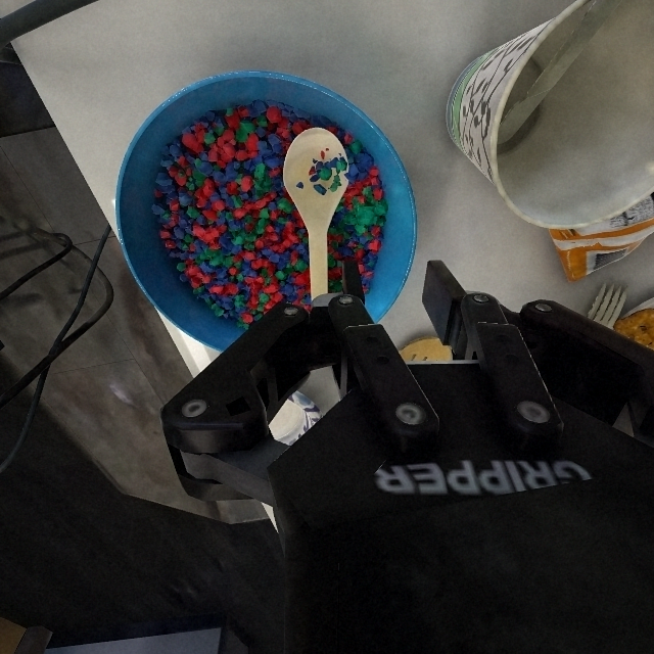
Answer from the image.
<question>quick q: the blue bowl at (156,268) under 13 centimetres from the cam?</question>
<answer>No</answer>
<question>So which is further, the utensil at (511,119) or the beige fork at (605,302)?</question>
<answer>The beige fork</answer>
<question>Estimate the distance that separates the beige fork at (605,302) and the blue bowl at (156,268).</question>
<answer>36.0 centimetres</answer>
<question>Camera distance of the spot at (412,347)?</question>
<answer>34.1 centimetres</answer>
